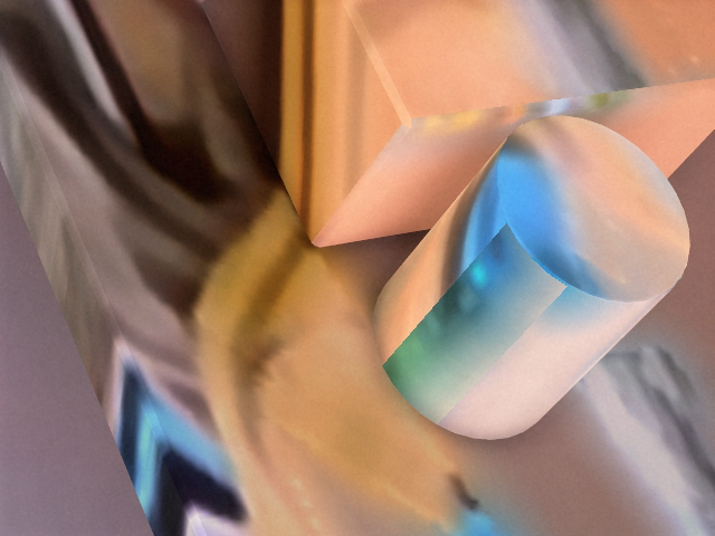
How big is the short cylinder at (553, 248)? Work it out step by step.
Physical size ≈ 10.2 cm
Opposite edges: (404, 398), (646, 156)
Size in the image = √((646 − 404)² + (398 − 156)²) = 342 px
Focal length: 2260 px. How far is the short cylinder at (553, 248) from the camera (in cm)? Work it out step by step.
Depth = focal length × physical size ÷ size in the image = 2260 × 10.2 ÷ 342 = 67.4 cm
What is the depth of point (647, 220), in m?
0.65
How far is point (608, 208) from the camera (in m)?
0.64
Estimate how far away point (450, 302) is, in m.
0.65
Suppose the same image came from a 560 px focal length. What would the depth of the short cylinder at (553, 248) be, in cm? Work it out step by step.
Depth = focal length × physical size ÷ size in the image = 560 × 10.2 ÷ 342 = 16.7 cm
